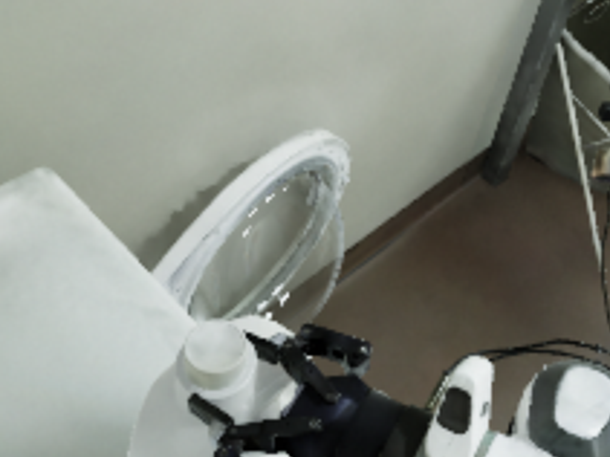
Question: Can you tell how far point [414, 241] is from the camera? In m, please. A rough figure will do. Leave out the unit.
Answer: 2.6

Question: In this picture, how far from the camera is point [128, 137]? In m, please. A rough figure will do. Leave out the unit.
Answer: 1.5

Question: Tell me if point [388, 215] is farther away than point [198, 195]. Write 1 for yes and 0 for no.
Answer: 1

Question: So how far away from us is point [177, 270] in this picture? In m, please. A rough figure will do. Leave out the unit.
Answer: 1.6

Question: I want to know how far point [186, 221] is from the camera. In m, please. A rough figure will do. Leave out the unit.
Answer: 1.8

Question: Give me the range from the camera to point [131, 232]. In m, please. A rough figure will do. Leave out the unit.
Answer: 1.7

